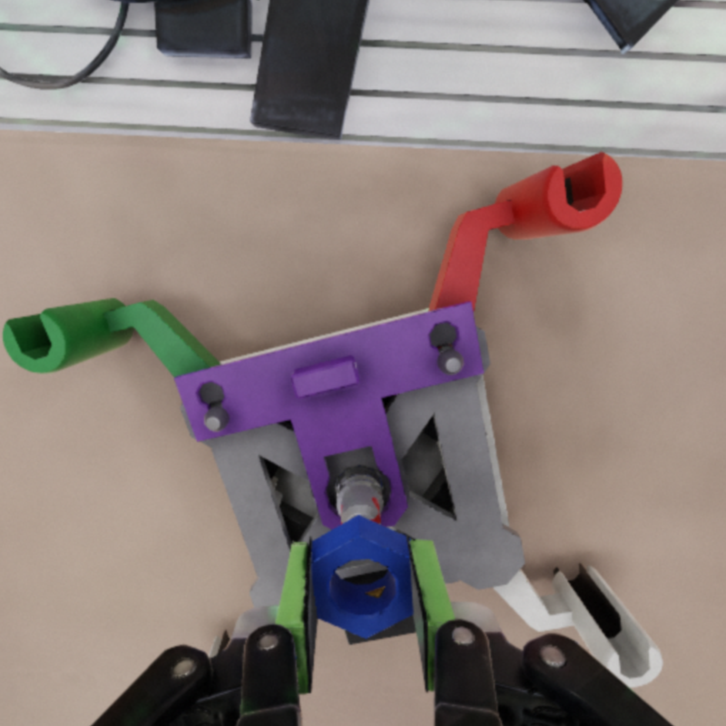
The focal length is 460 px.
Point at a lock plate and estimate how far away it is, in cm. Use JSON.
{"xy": [397, 351], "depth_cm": 18.5}
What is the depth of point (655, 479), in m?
0.250
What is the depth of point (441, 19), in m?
0.310
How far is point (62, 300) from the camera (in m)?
0.234
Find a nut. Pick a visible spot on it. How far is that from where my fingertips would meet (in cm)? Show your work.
Where the fingertips would meet: pixel (361, 567), depth ≈ 15.4 cm
Nut: pixel (390, 599), depth ≈ 14.7 cm
Ahead = object depth - fingertip depth = 14.7 - 15.4 = -0.7 cm
Right of the fingertips ≈ 0.9 cm
Down from the fingertips ≈ 0.8 cm
Straight-line distance = sqrt(ahead^2 + right^2 + down^2) = sqrt((-0.7)^2 + 0.9^2 + 0.8^2) = 1.4 cm
